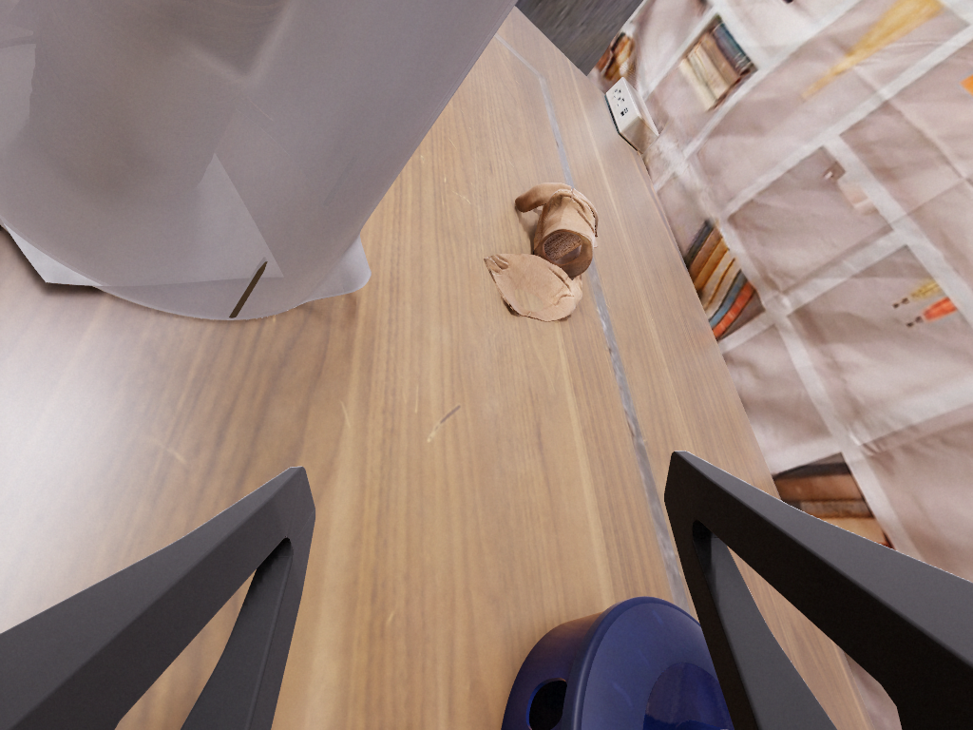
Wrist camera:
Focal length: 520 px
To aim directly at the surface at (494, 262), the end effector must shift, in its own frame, down.
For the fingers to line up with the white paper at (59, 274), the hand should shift 15.6 cm to the left.
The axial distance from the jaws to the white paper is 10.3 cm.
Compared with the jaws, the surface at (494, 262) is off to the right.
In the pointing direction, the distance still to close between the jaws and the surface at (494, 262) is 31.5 cm.
